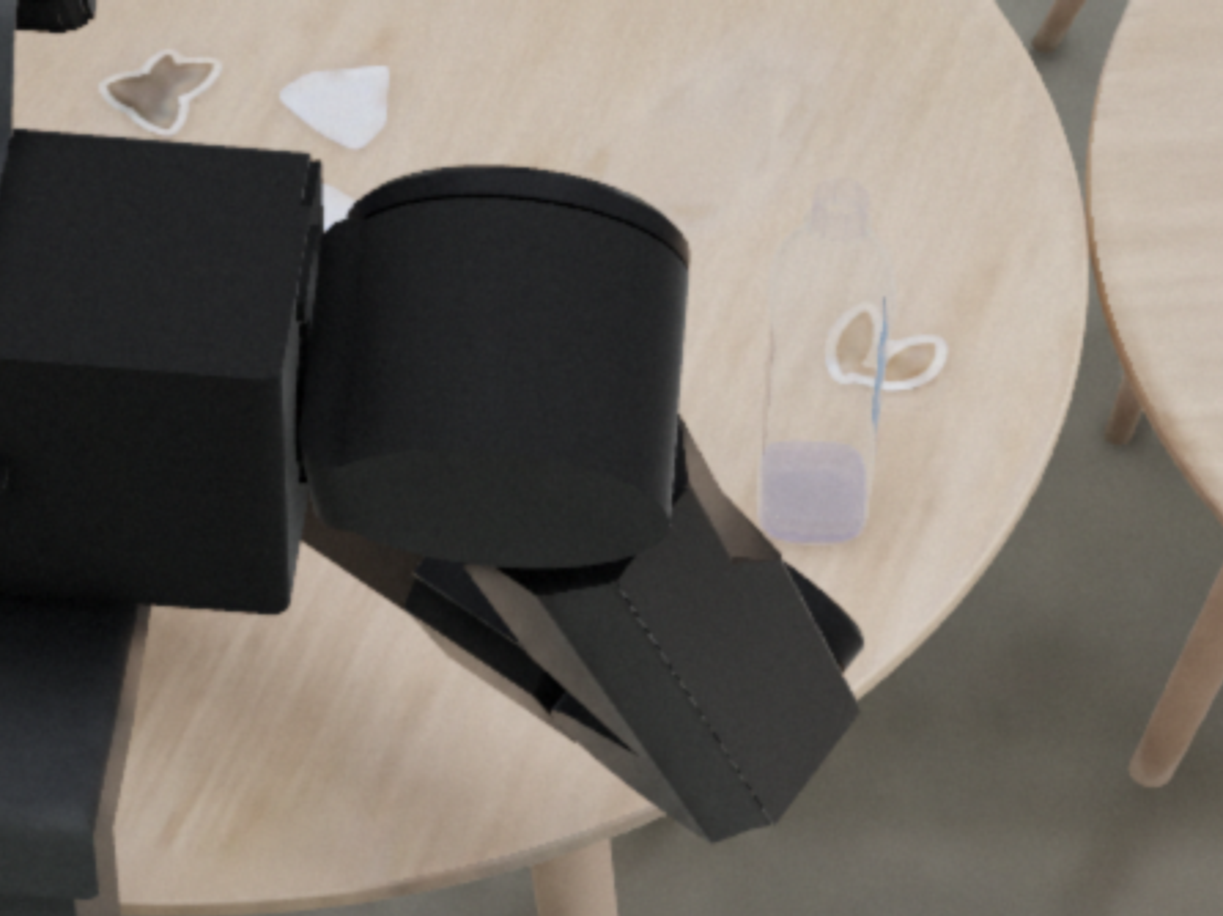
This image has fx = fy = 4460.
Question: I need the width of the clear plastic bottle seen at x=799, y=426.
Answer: Roughly 0.06 m

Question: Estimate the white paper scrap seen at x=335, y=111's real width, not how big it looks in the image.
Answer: Roughly 0.05 m

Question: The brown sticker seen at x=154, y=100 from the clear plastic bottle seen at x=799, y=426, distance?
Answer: Roughly 0.46 m

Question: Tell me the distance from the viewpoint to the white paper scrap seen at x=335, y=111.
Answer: Roughly 2.38 m

